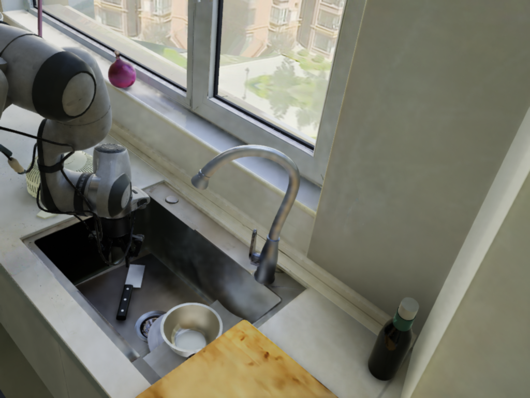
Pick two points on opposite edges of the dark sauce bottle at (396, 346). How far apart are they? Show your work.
Actual size: about 6.4 cm
Edge pixels: (377, 337), (407, 351)
Size in the image = sqrt((407 - 377)^2 + (351 - 337)^2) = 33 px
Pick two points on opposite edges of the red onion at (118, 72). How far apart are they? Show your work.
Actual size: about 8.9 cm
Edge pixels: (110, 81), (129, 62)
Size in the image = sqrt((129 - 110)^2 + (81 - 62)^2) = 27 px
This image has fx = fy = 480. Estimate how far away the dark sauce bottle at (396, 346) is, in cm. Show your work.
Depth = focal length * actual size / size in the image = 480 * 6.4 / 33 = 93.1 cm
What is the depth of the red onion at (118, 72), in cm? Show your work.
Depth = focal length * actual size / size in the image = 480 * 8.9 / 27 = 158.2 cm
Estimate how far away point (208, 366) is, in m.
0.971
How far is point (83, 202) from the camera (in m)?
1.038
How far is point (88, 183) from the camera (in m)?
1.043
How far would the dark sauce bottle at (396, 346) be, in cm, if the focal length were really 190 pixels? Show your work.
Depth = focal length * actual size / size in the image = 190 * 6.4 / 33 = 36.8 cm
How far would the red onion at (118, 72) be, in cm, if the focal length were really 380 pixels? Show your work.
Depth = focal length * actual size / size in the image = 380 * 8.9 / 27 = 125.3 cm
